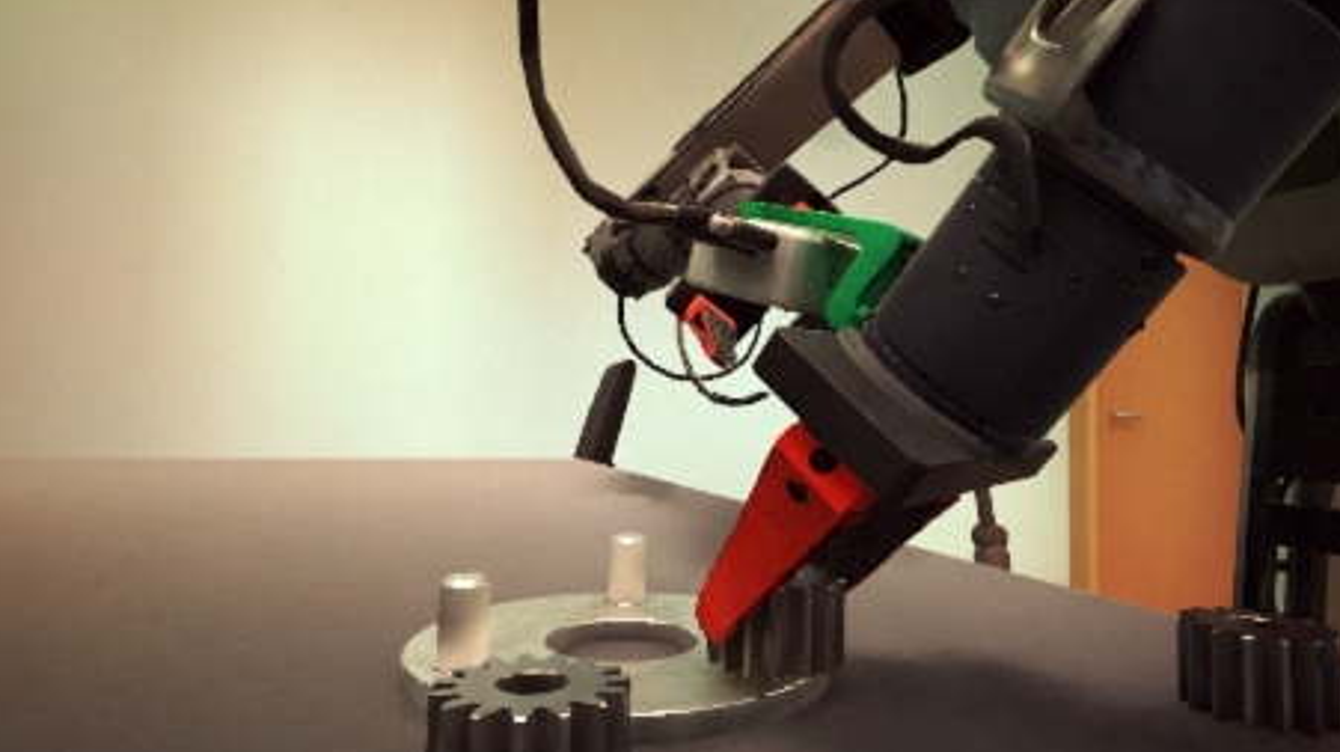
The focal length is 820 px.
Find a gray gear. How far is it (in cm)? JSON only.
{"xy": [1290, 685], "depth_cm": 22.6}
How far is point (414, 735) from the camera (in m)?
0.21
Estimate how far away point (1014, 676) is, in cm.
27.1
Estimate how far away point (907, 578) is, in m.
0.43
